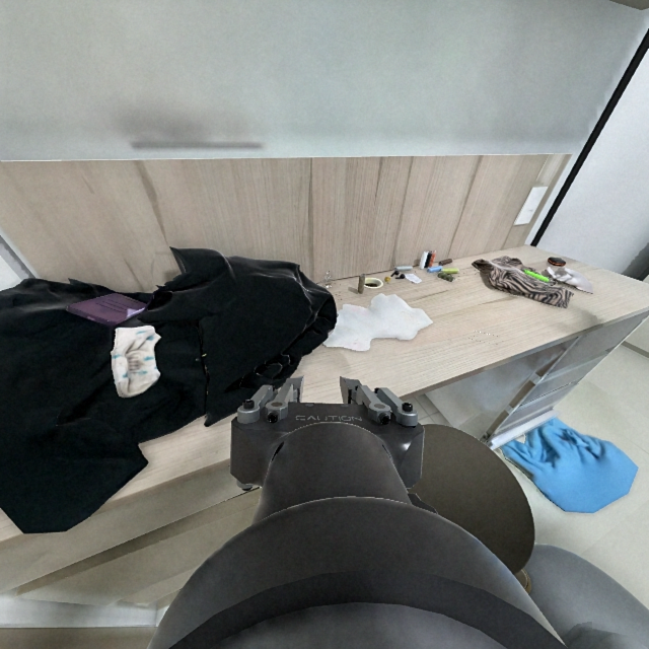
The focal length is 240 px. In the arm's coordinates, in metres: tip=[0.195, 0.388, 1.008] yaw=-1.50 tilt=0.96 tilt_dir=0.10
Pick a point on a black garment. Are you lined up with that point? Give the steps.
Black garment: at (256, 308)
Where the gripper would land if it went straight down: (321, 554)
Error right in the picture ~ -0.132 m
Error up in the picture ~ 0.243 m
Picture right, in the arm's axes = (cos(yaw), sin(yaw)) = (cos(-1.50), sin(-1.50)) = (0.071, -0.997)
Picture up, in the arm's axes = (-sin(yaw), cos(yaw)) = (0.997, 0.071)
Move = error right * picture right + error up * picture up = -0.132 * (0.071, -0.997) + 0.243 * (0.997, 0.071) = (0.233, 0.149) m
Goal = tip + move = (0.195, 0.388) + (0.233, 0.149) = (0.428, 0.537) m
Distance to move = sqrt(0.233**2 + 0.149**2) = 0.277 m
Lined up (within 0.02 m)? 0.277 >= 0.02, so no
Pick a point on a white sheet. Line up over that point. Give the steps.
White sheet: at (391, 322)
Where the gripper would land if it went straight down: (321, 554)
Error right in the picture ~ 0.174 m
Error up in the picture ~ 0.317 m
Picture right, in the arm's axes = (cos(yaw), sin(yaw)) = (cos(-1.50), sin(-1.50)) = (0.071, -0.997)
Picture up, in the arm's axes = (-sin(yaw), cos(yaw)) = (0.997, 0.071)
Move = error right * picture right + error up * picture up = 0.174 * (0.071, -0.997) + 0.317 * (0.997, 0.071) = (0.328, -0.151) m
Goal = tip + move = (0.195, 0.388) + (0.328, -0.151) = (0.523, 0.237) m
Distance to move = sqrt(0.328**2 + (-0.151)**2) = 0.361 m
Lined up before the move (within 0.02 m)? 0.361 >= 0.02, so no
